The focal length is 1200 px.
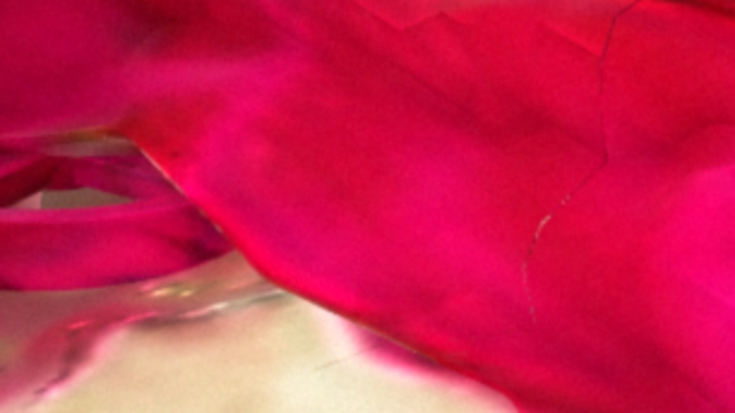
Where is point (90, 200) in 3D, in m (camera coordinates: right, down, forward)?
(-0.042, -0.001, 0.185)

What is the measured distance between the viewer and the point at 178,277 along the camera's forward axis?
16.8 cm

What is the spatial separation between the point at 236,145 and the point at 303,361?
0.027m

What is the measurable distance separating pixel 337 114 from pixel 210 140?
0.016 meters

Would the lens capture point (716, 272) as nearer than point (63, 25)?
Yes

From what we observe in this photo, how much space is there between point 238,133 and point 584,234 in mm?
45

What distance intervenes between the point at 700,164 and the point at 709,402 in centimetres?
2.5

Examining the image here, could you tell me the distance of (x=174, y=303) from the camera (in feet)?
0.525

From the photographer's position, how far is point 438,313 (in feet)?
0.403

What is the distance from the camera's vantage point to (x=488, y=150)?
0.448 feet

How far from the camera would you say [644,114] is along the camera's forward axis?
0.407ft

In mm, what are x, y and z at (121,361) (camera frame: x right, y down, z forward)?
(-29, 18, 145)

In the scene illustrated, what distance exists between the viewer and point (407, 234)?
0.127 meters

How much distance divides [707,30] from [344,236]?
45mm

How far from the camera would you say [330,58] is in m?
0.150

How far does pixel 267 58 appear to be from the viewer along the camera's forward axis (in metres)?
0.153

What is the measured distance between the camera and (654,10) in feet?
0.398

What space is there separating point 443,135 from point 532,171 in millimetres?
15

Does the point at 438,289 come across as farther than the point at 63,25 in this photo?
No

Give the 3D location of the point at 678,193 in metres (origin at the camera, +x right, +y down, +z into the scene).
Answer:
(0.031, -0.001, 0.117)
